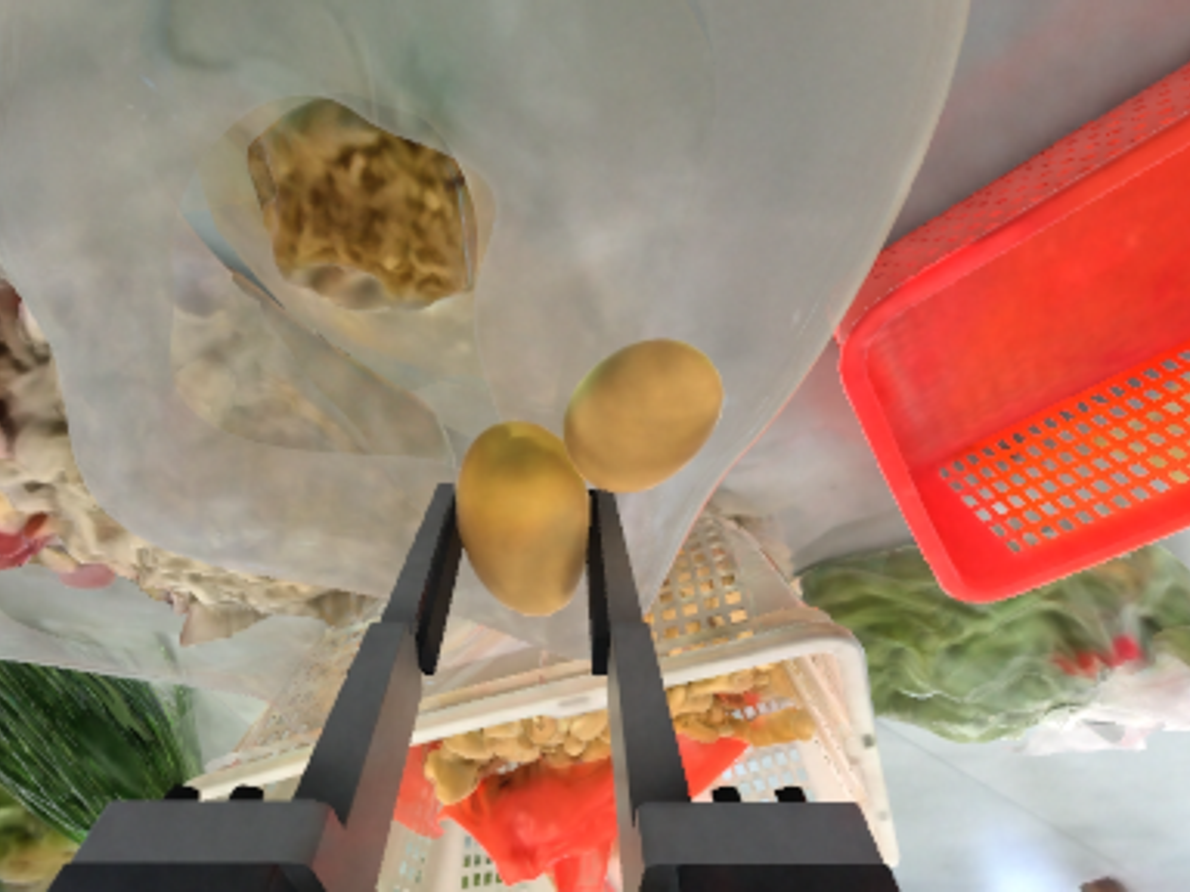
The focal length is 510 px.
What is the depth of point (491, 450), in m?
0.107
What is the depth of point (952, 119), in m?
0.277
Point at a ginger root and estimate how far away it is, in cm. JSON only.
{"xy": [757, 732], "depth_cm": 51.0}
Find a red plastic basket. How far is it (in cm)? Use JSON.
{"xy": [968, 301], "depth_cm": 32.7}
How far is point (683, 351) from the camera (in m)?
0.082
